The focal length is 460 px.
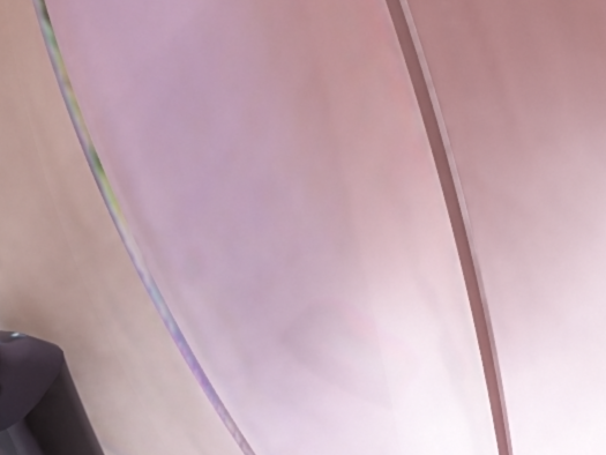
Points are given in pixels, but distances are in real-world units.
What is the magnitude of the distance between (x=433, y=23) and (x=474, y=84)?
16 millimetres

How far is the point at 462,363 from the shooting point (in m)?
0.115

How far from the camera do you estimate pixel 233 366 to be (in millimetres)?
117

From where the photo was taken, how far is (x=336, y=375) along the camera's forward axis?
116mm

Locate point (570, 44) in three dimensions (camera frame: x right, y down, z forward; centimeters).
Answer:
(6.1, -4.1, 8.6)

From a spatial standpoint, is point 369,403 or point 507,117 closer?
point 507,117

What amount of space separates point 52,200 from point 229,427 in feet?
0.261

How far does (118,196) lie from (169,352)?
0.141 ft

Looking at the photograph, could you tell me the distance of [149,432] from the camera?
0.128 metres

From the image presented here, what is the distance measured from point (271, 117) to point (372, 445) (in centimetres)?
9.7

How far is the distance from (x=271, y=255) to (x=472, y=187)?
0.159 ft

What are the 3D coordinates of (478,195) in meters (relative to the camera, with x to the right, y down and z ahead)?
(0.040, -0.007, 0.100)

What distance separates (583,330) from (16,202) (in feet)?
0.518

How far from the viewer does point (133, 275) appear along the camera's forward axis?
0.108 metres

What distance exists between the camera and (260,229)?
0.103m

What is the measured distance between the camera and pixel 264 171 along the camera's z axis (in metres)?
0.098

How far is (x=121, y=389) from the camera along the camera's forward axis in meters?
0.122

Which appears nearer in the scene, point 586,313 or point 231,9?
point 231,9

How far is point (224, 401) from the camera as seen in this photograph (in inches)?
4.80

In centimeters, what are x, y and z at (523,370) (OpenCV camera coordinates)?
(6.2, 4.2, 11.8)

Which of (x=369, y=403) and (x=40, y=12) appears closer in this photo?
(x=40, y=12)
